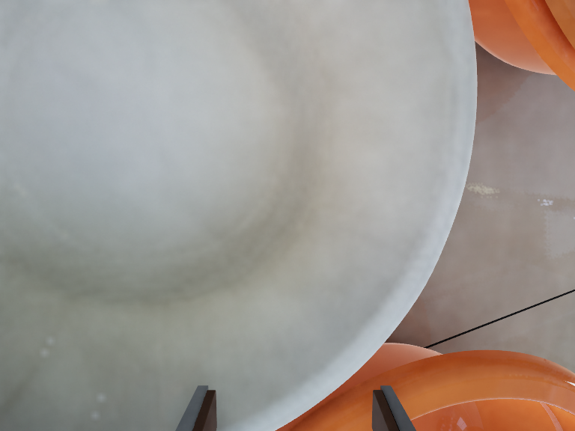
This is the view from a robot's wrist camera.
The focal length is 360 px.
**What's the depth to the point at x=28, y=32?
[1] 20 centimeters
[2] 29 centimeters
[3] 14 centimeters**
[1] 20 centimeters

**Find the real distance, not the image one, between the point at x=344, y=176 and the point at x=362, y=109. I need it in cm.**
4 centimeters

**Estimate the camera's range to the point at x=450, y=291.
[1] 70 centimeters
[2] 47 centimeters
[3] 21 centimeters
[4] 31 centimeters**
[4] 31 centimeters

